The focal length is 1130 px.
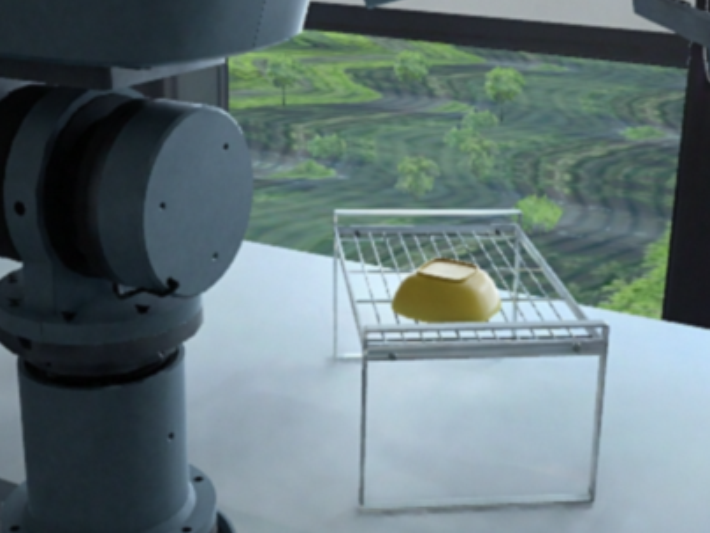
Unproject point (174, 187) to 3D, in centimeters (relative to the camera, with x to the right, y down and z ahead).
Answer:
(-9.6, -4.2, 60.1)

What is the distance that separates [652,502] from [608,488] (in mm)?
42

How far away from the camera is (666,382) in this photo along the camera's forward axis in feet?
4.132

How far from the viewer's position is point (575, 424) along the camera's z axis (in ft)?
3.807

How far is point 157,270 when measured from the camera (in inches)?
23.62

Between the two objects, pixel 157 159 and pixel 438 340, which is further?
pixel 438 340

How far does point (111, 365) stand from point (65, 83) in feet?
0.550

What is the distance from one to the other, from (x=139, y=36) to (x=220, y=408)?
2.324 ft

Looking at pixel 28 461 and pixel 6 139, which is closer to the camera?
pixel 6 139

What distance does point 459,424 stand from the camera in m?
1.156

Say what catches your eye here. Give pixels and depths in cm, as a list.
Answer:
- yellow bowl (440, 292): 100.6 cm
- wire shelf (540, 349): 96.5 cm

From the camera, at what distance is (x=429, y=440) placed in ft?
3.686

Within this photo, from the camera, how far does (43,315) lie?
0.635m

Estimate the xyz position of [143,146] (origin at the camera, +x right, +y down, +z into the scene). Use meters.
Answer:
(-0.110, -0.062, 0.586)

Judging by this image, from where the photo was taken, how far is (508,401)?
1207mm

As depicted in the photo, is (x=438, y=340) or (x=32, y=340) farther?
(x=438, y=340)

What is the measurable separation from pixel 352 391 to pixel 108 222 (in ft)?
2.183

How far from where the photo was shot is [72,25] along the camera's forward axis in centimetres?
52.2
